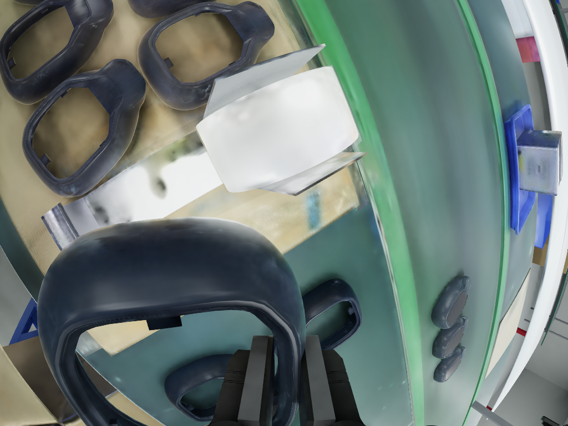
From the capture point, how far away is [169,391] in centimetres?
22.9

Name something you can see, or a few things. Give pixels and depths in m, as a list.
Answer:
- dark navy housing [108, 290]: 0.047 m
- dark ring housing [123, 92]: 0.165 m

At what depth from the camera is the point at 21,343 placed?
1.203 feet

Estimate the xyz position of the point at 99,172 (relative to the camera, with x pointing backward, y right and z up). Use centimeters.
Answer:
(-17.3, -14.5, 3.2)

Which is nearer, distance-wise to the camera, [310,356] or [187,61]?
[310,356]

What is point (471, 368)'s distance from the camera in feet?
2.340

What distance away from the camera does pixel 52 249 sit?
179 millimetres

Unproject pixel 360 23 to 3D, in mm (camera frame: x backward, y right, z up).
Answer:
(-272, 98, 243)

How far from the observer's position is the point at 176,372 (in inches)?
9.63

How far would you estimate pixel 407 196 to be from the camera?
1.153ft

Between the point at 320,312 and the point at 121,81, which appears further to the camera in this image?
the point at 320,312

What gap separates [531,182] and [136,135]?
79.7 cm

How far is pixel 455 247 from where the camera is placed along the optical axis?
0.438 meters

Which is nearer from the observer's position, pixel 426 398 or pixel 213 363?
pixel 213 363

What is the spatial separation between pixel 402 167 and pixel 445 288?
0.291m

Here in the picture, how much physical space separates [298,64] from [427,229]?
35.5 centimetres

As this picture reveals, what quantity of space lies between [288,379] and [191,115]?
0.213 m

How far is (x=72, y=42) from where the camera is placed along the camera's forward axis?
0.432 ft
